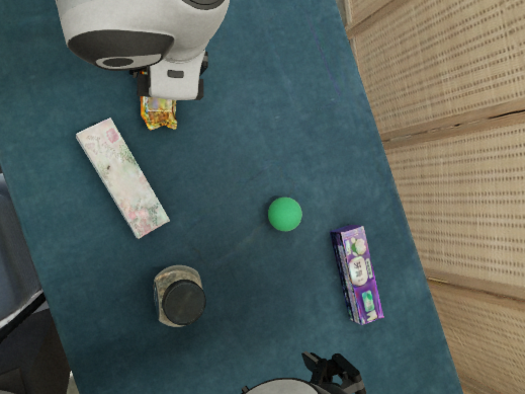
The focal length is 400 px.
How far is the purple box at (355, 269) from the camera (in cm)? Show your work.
Real span ~ 19.0 cm
Endpoints: (345, 225), (367, 322)
Apparent span = sqrt((367 - 345)**2 + (322 - 225)**2) = 99 px
Distance = focal length * real span / apparent span = 400 * 19.0 / 99 = 76.8 cm
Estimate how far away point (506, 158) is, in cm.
111.3
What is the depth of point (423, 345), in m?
0.872
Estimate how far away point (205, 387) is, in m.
0.708
